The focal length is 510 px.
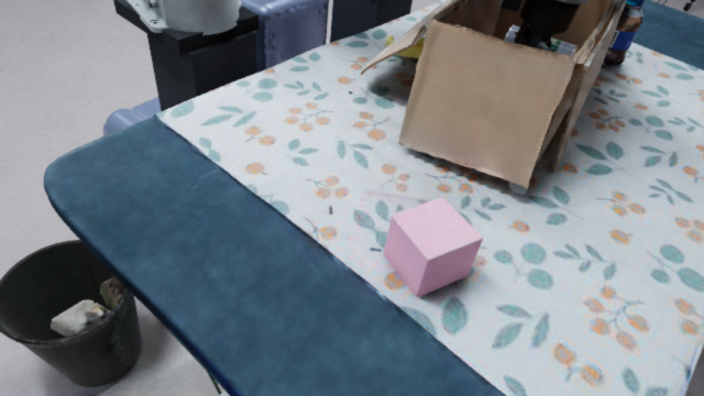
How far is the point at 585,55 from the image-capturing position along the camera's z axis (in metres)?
0.626

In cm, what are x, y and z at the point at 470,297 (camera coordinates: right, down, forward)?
(12.6, 10.6, 53.8)

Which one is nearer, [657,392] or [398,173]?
[657,392]

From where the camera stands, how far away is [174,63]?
35.78 inches

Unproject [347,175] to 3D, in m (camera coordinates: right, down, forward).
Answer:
(-0.006, -0.030, 0.663)

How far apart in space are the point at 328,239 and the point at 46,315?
0.933 meters

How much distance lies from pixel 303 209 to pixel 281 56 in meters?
0.587

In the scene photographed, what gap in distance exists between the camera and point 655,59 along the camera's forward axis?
1.023 m

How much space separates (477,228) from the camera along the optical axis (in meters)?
0.616

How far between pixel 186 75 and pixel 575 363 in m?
0.756

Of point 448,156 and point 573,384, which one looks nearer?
point 573,384

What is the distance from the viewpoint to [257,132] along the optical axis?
0.711 metres

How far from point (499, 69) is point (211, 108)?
1.335 ft

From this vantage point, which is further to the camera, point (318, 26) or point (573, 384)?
point (318, 26)

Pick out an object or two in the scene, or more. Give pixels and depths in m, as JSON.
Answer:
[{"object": "brown cardboard box", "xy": [477, 85], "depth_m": 0.647}, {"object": "pink cube block", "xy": [419, 242], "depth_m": 0.503}]

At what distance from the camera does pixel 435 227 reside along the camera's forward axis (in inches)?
20.53

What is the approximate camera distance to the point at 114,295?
42.95 inches

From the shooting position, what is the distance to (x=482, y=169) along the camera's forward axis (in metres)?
0.661
